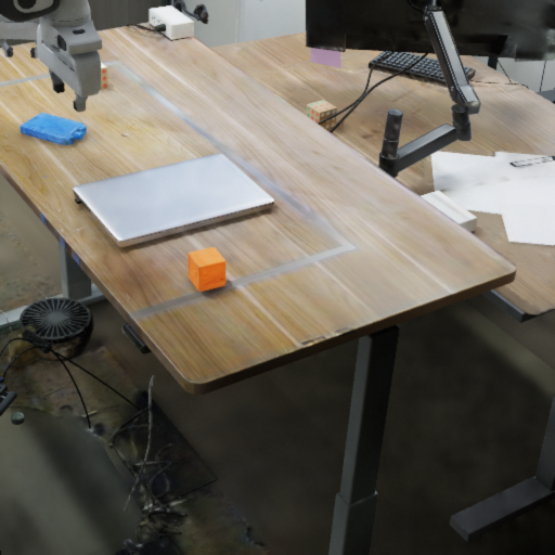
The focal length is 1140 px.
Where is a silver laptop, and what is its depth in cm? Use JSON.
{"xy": [111, 205], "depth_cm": 230.6}
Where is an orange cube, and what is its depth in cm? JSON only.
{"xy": [214, 273], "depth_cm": 209.8}
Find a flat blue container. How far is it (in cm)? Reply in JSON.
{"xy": [49, 125], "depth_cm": 259.9}
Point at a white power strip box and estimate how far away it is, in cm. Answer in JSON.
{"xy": [178, 27], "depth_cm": 308.9}
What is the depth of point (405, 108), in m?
3.08
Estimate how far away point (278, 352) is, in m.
1.96
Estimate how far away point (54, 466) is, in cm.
294.5
